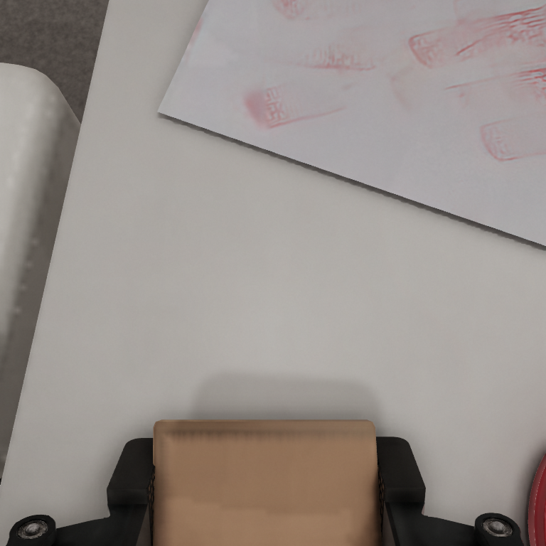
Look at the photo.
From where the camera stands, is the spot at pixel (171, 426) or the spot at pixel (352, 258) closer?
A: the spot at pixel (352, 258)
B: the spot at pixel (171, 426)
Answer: B
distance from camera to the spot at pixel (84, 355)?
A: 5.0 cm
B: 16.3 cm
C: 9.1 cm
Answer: B
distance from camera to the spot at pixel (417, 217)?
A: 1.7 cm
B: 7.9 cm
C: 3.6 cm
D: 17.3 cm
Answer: D
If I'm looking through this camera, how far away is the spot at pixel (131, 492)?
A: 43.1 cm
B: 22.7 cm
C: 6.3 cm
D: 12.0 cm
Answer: D
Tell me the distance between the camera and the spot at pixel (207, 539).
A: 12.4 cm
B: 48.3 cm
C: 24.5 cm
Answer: A
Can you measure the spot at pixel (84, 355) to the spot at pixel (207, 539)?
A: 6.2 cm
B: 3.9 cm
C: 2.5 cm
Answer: A
